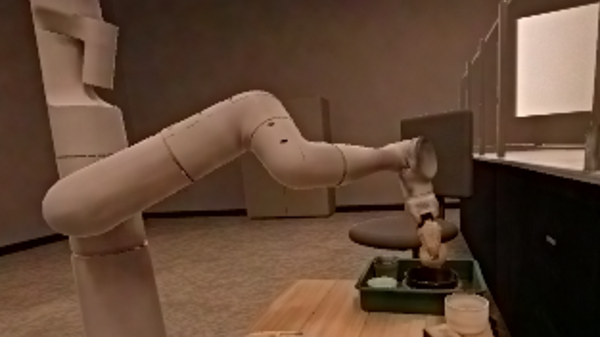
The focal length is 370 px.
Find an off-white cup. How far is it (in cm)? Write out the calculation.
Position in the image: (459, 313)
Edges: (444, 315), (488, 315)
Size in the image = 488 − 444 = 44 px
Actual size ≈ 9.5 cm
Depth = focal length × actual size / size in the image = 370 × 9.5 / 44 = 79.9 cm
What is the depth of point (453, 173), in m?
1.690
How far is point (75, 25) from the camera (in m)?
0.757
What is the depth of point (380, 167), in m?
0.882
